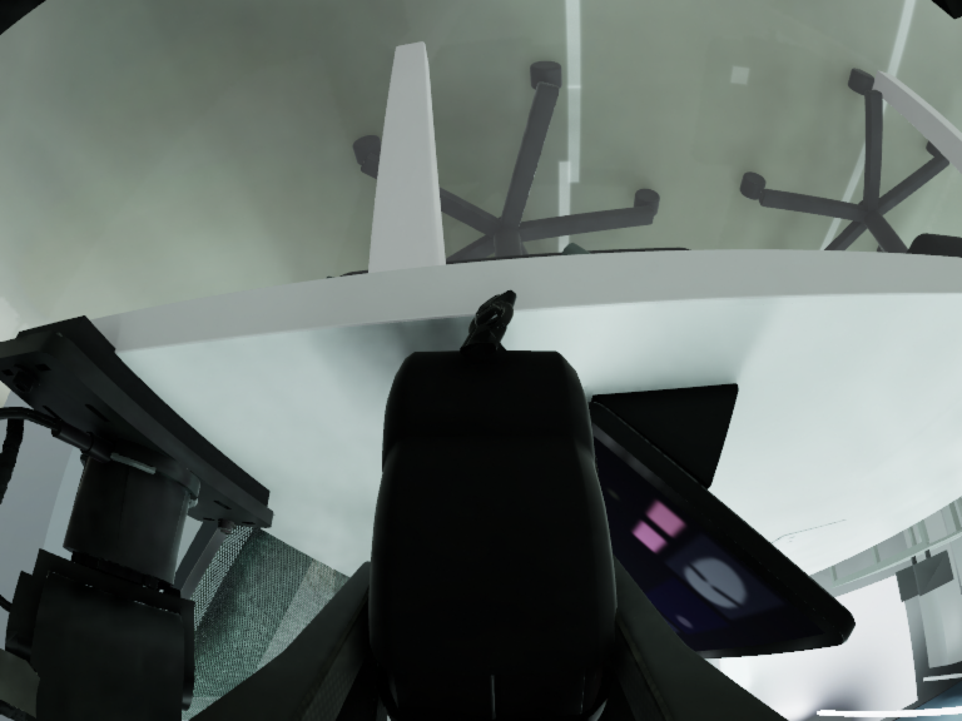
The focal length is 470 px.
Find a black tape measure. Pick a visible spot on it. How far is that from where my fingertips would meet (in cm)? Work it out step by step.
Where the fingertips would meet: pixel (487, 575), depth: about 9.4 cm
Black tape measure: pixel (464, 475), depth: about 7.5 cm
Ahead = object depth - fingertip depth = 7.5 - 9.4 = -1.9 cm
Right of the fingertips: about -0.4 cm
Down from the fingertips: about -2.8 cm
Straight-line distance = sqrt(ahead^2 + right^2 + down^2) = sqrt((-1.9)^2 + (-0.4)^2 + (-2.8)^2) = 3.4 cm
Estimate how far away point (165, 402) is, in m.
0.192
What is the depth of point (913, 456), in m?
0.298
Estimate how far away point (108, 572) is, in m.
0.150
